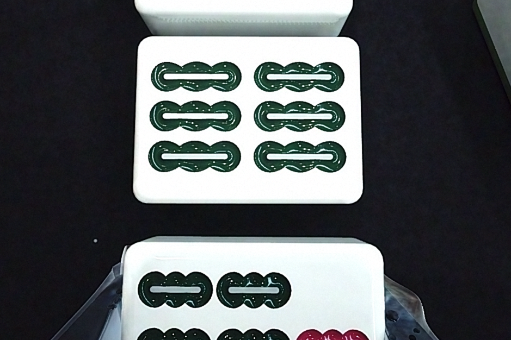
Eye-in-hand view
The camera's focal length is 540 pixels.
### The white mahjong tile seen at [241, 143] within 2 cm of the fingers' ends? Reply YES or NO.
NO

